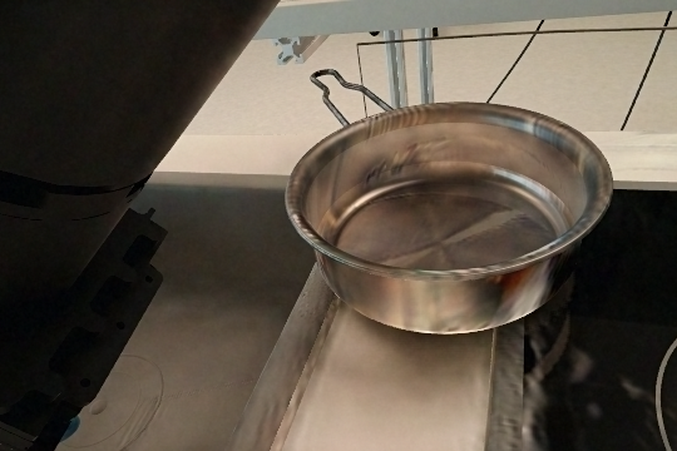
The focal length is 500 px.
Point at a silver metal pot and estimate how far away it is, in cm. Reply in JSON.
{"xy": [414, 194], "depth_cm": 19.8}
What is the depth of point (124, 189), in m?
0.102
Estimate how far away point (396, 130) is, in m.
0.194
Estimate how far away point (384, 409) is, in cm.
13.1
